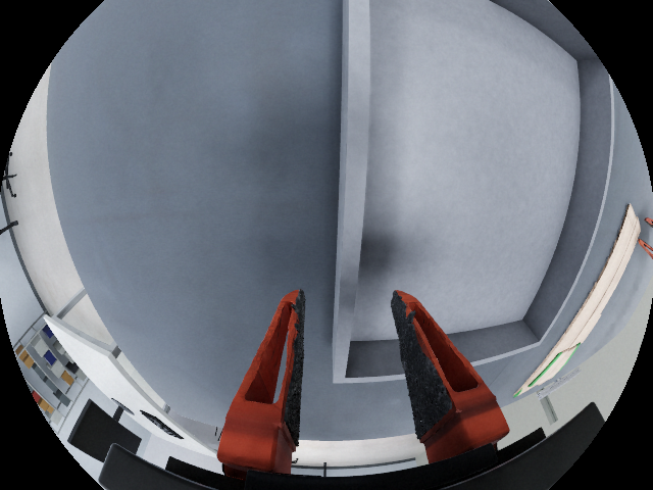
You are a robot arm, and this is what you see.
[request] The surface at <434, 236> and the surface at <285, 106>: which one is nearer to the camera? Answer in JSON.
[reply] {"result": "surface at <285, 106>"}
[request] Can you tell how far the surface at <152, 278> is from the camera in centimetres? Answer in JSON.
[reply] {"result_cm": 15.2}
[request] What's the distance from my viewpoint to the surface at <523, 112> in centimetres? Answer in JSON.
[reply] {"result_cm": 9.1}
